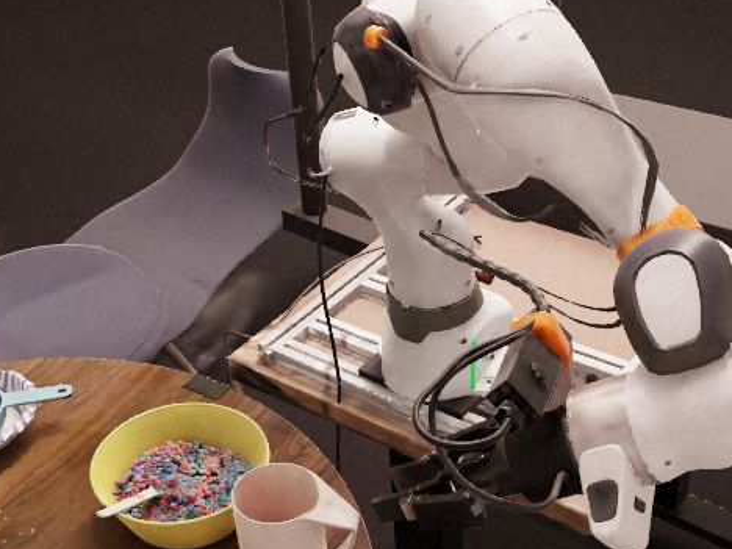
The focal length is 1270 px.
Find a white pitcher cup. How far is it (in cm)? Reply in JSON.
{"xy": [280, 529], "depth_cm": 109.5}
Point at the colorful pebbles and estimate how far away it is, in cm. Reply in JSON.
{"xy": [186, 480], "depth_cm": 126.4}
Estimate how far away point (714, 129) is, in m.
2.031
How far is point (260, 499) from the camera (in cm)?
117.3
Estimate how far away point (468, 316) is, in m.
1.618
